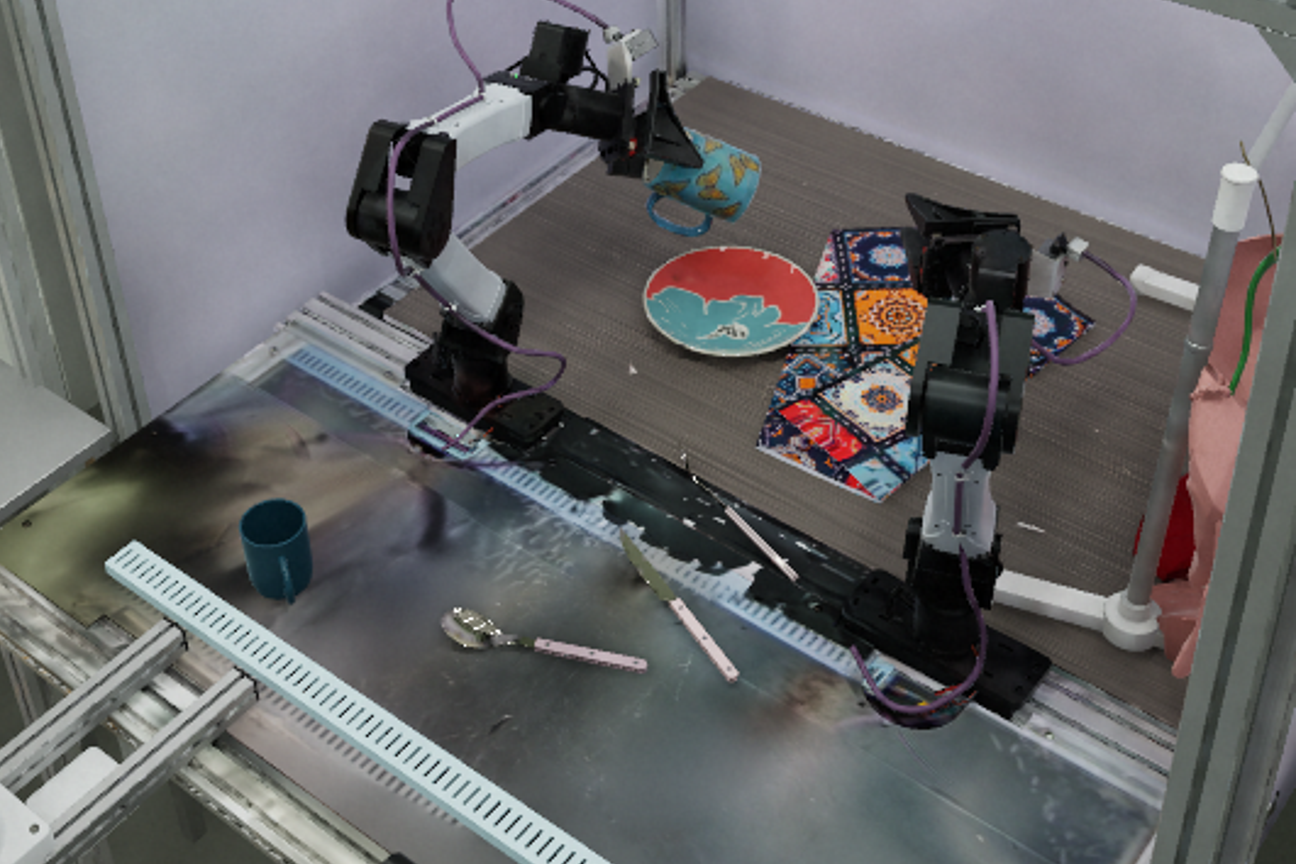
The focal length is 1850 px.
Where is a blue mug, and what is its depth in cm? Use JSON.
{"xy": [735, 172], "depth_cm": 214.8}
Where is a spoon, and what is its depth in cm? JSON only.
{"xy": [486, 633], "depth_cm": 187.8}
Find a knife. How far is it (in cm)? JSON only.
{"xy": [648, 569], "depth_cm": 193.2}
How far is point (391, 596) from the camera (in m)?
1.931
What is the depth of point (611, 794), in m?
1.712
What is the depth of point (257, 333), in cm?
230.5
